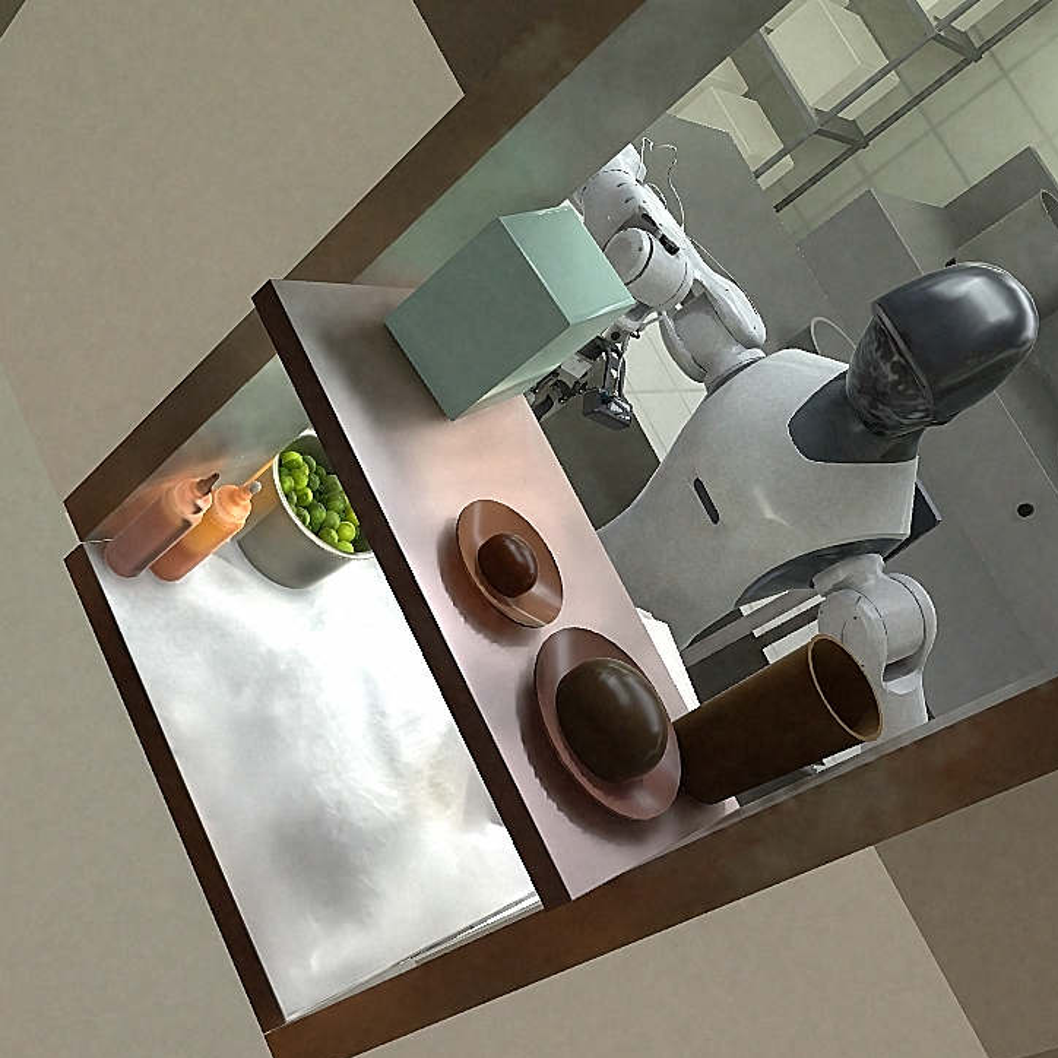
Q1. Quick check: width of the tall brown container at 732,743 in millimetres? Just the number.
A1. 86

Q2. What's the physical length of the tall brown container at 732,743 in millimetres? Just the number.
A2. 169

Q3. Give me the width of the pale green box at 547,268, please. Measure in millimetres. Just the number.
A3. 199

Q4. which one is more distant the pale green box at 547,268 or the reddish-brown squeeze bottle at 186,501
A4. reddish-brown squeeze bottle

